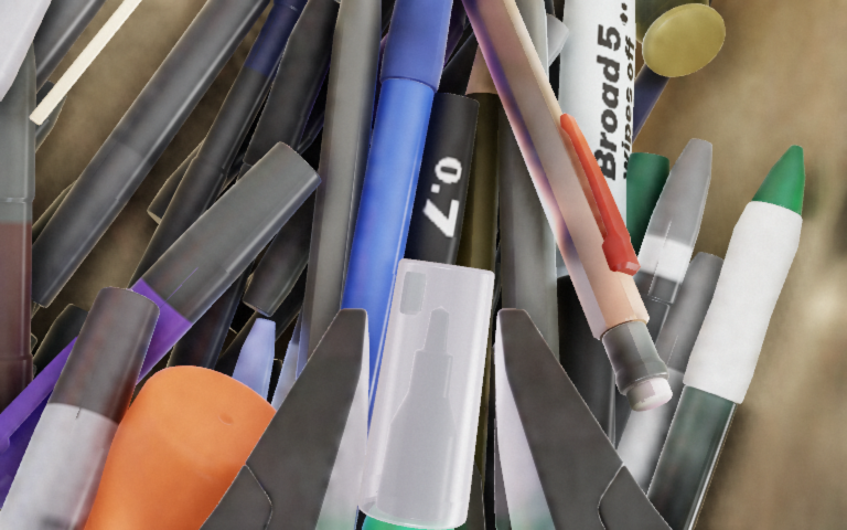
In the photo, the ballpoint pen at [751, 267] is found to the right of the gripper.
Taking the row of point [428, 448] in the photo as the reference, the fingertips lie above it.
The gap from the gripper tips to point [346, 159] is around 3.8 cm.
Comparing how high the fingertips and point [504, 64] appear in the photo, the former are lower.
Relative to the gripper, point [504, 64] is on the right.
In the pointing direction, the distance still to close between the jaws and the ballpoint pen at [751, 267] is 1.7 cm.
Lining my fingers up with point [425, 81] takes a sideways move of 0.1 cm left.
